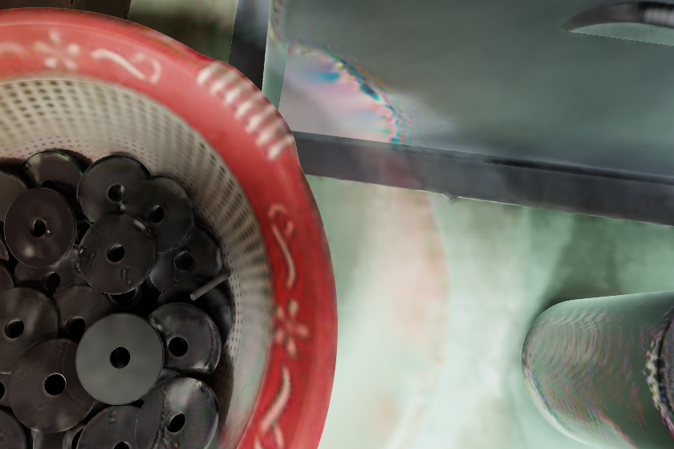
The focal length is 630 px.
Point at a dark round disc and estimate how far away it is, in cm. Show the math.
Position in the image: (130, 236)
Endpoints: (116, 214), (116, 294)
Span in the image = 294 - 214 = 80 px
True span ≈ 3.1 cm
Distance from the camera = focal length × true span / span in the image = 630 × 3.1 / 80 = 24.4 cm
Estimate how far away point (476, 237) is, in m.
0.266
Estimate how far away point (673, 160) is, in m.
0.251
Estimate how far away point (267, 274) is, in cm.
19.6
